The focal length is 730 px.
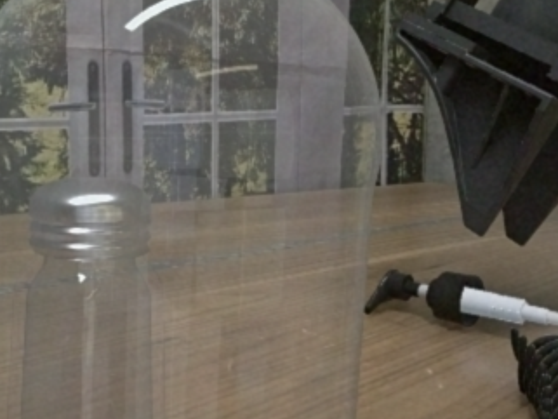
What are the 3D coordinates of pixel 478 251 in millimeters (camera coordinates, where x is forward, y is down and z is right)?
(678, 38, 178)

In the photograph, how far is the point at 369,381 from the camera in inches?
13.42

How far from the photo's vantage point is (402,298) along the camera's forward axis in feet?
1.50

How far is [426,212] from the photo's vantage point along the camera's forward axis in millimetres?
906

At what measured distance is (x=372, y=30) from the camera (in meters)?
1.15

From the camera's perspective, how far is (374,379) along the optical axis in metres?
0.34

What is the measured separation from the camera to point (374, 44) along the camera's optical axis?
1.16 m

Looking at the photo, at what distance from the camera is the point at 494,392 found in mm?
340

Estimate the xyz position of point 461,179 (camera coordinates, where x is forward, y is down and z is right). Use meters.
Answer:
(0.403, -0.016, 0.097)

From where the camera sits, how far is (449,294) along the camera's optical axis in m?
0.43
